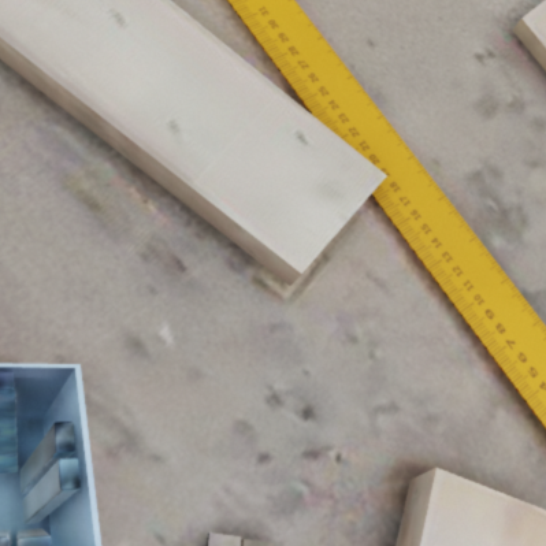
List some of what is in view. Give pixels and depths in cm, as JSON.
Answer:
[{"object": "pale wooden board", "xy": [233, 123], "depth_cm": 44.6}]

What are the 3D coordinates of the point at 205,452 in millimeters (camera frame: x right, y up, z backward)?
(-32, -86, -403)

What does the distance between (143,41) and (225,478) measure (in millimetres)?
227

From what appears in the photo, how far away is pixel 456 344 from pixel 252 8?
0.747 ft

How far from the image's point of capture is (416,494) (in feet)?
1.340

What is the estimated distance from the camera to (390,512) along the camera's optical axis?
0.416 meters

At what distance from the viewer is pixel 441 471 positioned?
39.6 centimetres

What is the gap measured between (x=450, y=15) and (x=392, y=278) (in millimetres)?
195

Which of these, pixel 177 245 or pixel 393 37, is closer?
pixel 177 245

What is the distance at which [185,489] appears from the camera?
394 mm

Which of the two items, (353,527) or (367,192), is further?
(367,192)

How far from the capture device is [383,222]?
481 mm

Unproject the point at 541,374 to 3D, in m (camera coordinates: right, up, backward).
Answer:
(0.149, -0.056, -0.463)

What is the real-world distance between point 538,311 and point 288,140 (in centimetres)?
17.7

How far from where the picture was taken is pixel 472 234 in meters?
0.487

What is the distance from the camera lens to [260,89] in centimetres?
45.7

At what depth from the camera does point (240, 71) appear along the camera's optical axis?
1.503ft

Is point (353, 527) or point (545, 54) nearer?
point (353, 527)
